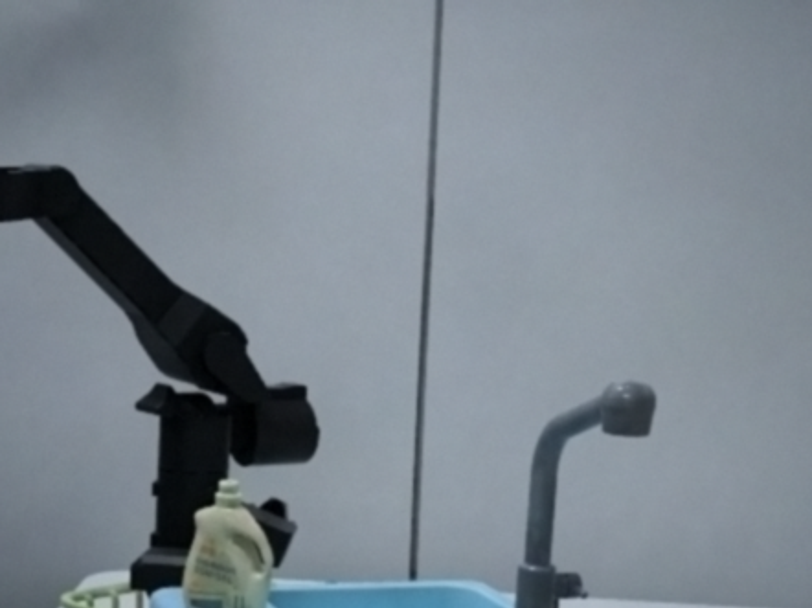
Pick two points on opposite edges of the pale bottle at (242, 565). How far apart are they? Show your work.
True size ~ 5.8 cm
Opposite edges: (189, 556), (271, 570)
Size in pixels = sqrt((271 - 189)**2 + (570 - 556)**2) = 83 px
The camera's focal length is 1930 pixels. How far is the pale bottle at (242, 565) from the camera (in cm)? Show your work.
Distance = focal length * true size / size in pixels = 1930 * 5.8 / 83 = 134.9 cm
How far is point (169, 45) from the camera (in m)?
1.82
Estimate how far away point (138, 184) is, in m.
1.85
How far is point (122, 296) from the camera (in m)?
1.48
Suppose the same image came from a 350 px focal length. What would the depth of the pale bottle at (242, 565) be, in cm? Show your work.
Distance = focal length * true size / size in pixels = 350 * 5.8 / 83 = 24.5 cm
